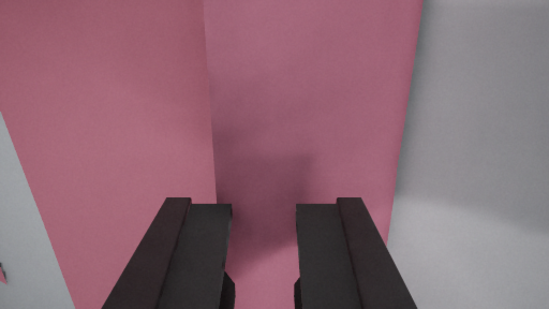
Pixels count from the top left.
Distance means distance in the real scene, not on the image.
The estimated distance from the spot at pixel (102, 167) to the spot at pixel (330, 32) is 4.9 inches.
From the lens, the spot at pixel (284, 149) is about 3.7 inches away.
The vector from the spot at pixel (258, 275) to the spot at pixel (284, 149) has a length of 1.2 inches.
